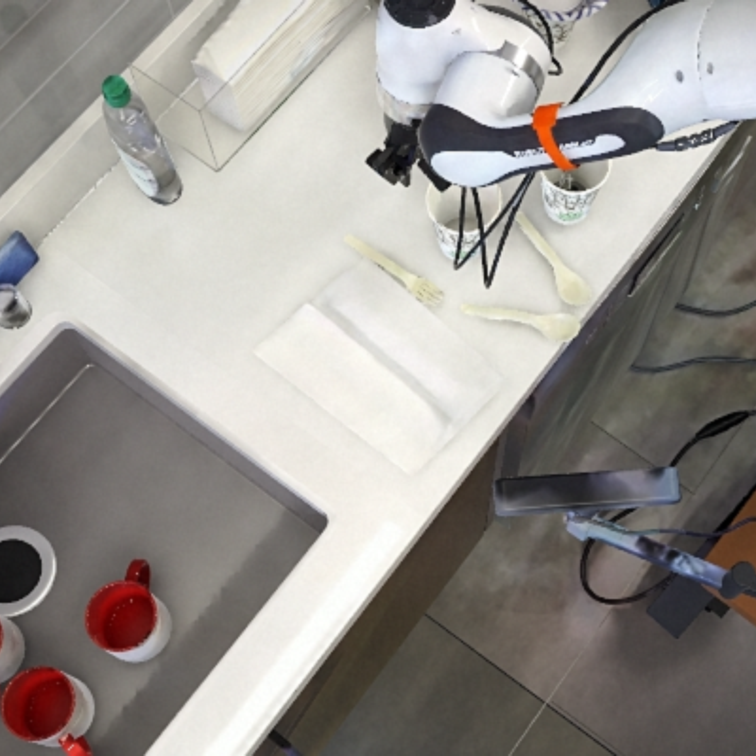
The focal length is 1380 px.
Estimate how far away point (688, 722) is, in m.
2.40
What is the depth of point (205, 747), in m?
1.50
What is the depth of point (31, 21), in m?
1.44
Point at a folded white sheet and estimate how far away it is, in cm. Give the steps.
Position in the image: (378, 386)
Opposite edges: (308, 302), (457, 431)
Apparent span = sqrt((457 - 308)^2 + (431 - 302)^2) = 197 px
Actual span: about 24.2 cm
Distance from the camera = focal length * actual span / apparent span = 1380 * 24.2 / 197 = 169.5 cm
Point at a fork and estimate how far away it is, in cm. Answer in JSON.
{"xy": [416, 286], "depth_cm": 169.6}
